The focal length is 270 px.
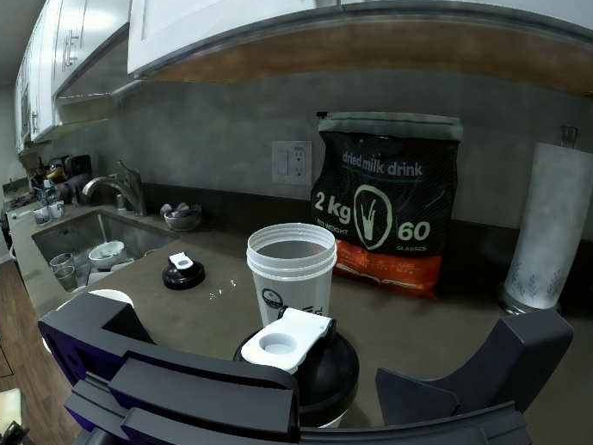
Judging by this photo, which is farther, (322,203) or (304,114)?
(304,114)

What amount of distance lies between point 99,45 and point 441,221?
2.888 ft

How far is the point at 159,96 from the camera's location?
853 mm

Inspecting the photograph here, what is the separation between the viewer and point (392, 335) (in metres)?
0.37

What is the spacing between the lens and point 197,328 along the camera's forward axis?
1.303 ft

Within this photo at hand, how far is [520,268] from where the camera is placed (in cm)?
35.6

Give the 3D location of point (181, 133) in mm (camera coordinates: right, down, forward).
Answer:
(-408, -309, 852)

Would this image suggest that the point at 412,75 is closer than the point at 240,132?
Yes

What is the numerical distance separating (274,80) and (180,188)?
521mm

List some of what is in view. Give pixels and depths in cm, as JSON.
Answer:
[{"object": "black lid", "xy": [187, 279], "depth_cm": 50.1}, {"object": "white paper towel roll", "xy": [566, 174], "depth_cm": 25.1}, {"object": "cabinet door", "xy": [36, 134], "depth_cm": 104.9}]

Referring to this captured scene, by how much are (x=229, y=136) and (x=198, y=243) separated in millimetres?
324

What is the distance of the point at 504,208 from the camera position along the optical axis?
473 millimetres

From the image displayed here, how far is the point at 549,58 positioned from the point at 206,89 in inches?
33.83

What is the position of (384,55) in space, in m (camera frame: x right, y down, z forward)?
(0.156, -0.299, 0.400)

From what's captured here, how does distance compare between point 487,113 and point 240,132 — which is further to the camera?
point 240,132

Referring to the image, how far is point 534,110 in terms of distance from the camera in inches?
14.60

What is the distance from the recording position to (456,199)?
524 mm

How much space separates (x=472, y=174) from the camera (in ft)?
1.60
